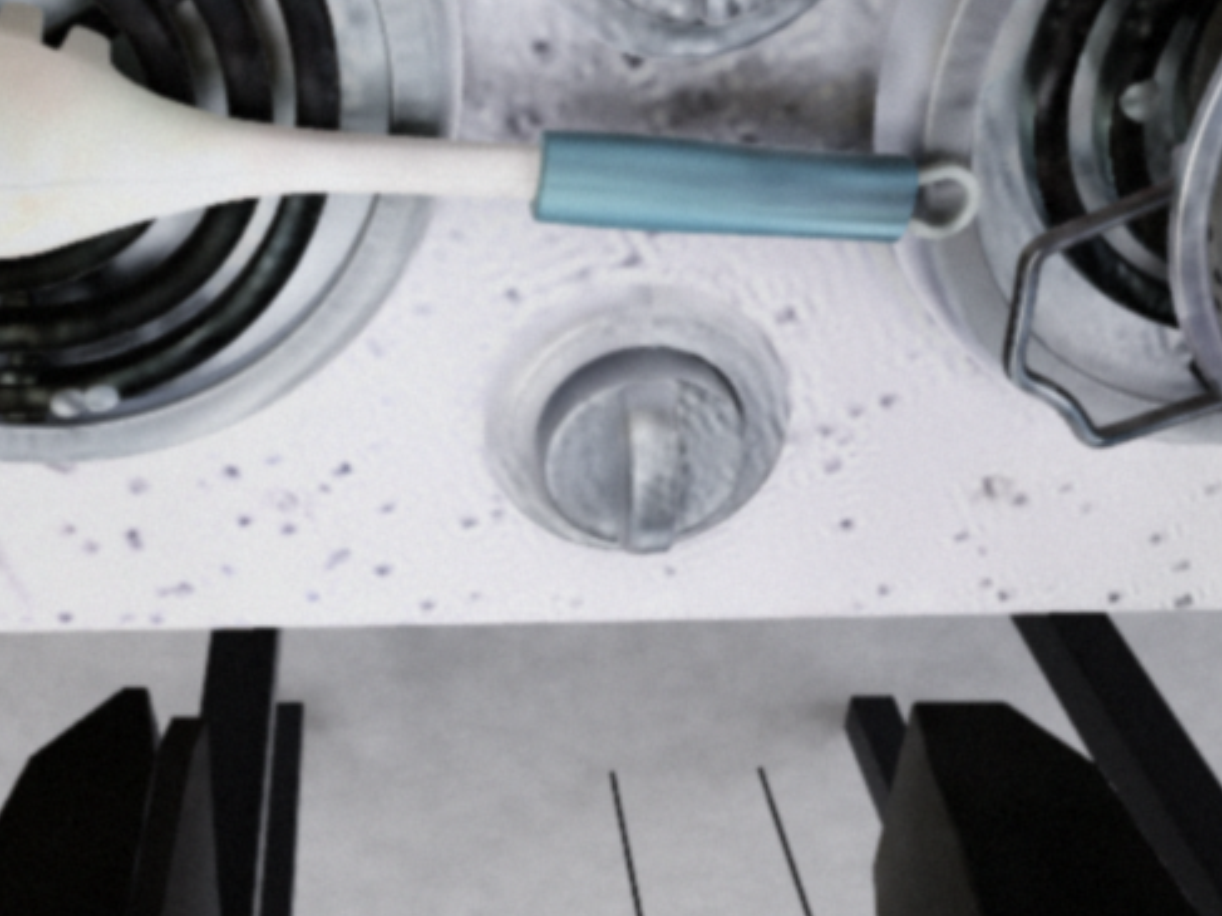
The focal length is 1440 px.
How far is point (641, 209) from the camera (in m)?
0.212
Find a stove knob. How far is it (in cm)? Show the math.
Pixel: (613, 425)
Endpoints: (567, 519), (714, 371)
Apparent size = √((714 - 567)² + (519 - 371)²) = 209 px
True size ≈ 3.7 cm
Depth = focal length · true size / apparent size = 1440 · 3.7 / 209 = 25.5 cm
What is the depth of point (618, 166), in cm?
20.8
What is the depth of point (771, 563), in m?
0.278
